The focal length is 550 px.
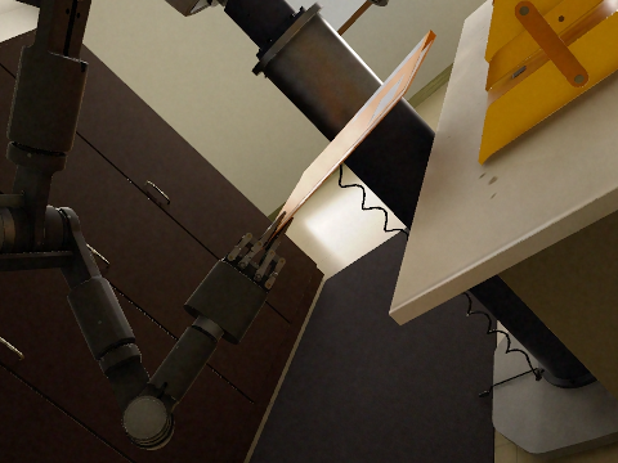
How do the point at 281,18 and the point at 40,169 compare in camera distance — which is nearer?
the point at 40,169

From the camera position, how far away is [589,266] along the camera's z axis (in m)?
0.543

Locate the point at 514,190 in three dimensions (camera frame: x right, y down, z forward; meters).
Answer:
(0.209, -0.041, 0.558)

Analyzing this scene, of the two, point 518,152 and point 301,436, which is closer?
point 518,152

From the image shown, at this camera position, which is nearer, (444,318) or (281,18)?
(281,18)

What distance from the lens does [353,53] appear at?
106.7cm

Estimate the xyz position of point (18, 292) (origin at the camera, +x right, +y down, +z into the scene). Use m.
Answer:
(-1.055, 0.222, 2.019)

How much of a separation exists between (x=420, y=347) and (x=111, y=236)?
139.7 centimetres

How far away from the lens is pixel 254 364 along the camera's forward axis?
257.7 centimetres

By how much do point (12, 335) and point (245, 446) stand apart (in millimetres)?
1030

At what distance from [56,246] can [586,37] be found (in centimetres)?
72.0

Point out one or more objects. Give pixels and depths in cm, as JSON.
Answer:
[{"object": "orange folder", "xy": [330, 169], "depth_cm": 74.7}]

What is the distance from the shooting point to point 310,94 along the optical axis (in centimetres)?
105.1

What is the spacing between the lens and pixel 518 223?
50.5 centimetres

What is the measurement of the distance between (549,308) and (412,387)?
1257 millimetres

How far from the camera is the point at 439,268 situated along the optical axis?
0.559 meters

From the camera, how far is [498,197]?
57.3cm

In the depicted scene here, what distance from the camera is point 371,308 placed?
244.3 cm
